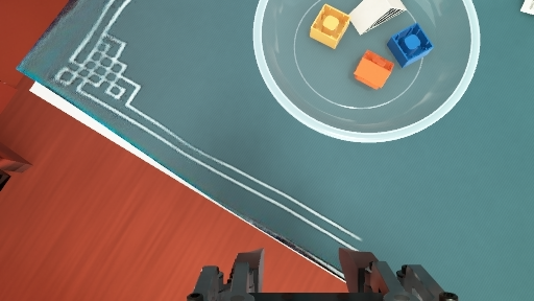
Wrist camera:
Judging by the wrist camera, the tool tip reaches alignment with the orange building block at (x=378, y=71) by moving up.
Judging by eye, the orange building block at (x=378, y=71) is 370 mm from the camera.
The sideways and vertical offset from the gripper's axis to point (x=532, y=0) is 266 mm right and 222 mm up.
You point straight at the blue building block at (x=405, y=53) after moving 116 mm right and 157 mm up.
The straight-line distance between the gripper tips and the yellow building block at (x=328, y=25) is 257 mm.
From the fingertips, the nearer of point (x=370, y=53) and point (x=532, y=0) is point (x=370, y=53).
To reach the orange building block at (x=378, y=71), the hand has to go right.
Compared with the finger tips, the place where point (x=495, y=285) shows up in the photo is lower.
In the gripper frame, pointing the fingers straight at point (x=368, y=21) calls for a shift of 83 mm right and 197 mm up.
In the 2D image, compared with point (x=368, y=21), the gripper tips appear lower.
